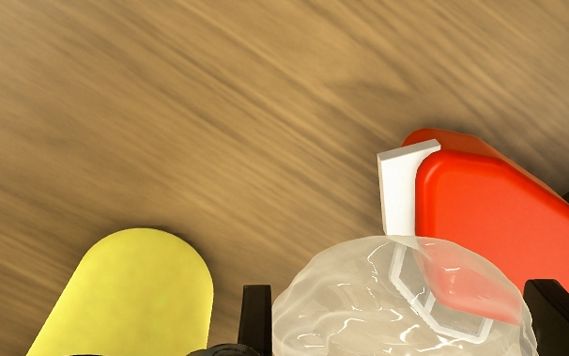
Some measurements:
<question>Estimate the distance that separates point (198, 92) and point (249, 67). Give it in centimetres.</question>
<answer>about 2.9 cm</answer>
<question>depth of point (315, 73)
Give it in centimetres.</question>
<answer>about 31.5 cm</answer>
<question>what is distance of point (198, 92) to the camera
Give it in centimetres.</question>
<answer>about 31.7 cm</answer>
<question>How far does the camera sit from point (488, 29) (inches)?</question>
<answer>about 12.2 in</answer>
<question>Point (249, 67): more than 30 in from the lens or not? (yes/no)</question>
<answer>no</answer>
